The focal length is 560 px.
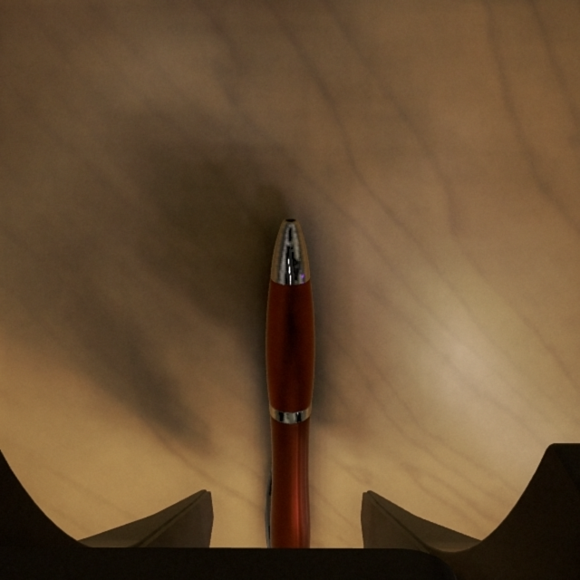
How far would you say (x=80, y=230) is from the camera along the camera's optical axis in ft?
0.469

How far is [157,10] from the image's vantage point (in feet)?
0.402

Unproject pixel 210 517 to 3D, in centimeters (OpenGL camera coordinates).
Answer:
(-2.2, -6.3, -15.4)

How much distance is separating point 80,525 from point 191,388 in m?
0.068

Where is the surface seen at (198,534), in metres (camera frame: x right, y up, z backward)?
(-0.022, -0.060, -0.136)

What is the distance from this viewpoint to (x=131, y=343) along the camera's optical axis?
0.516ft

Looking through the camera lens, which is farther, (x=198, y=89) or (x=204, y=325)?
(x=204, y=325)

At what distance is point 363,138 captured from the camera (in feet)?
0.443

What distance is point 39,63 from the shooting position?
12.6cm

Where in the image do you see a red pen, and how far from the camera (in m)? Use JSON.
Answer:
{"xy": [283, 384], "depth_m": 0.148}

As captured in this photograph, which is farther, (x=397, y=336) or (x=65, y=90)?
(x=397, y=336)

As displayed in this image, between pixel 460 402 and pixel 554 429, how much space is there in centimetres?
3.2

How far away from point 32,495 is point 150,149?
0.120 meters

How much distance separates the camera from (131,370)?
6.33 inches

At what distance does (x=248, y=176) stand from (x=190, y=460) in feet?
0.303

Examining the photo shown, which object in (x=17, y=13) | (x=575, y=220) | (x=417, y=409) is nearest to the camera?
(x=17, y=13)

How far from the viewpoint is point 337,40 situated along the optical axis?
0.126 m

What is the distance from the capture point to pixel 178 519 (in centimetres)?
11.5
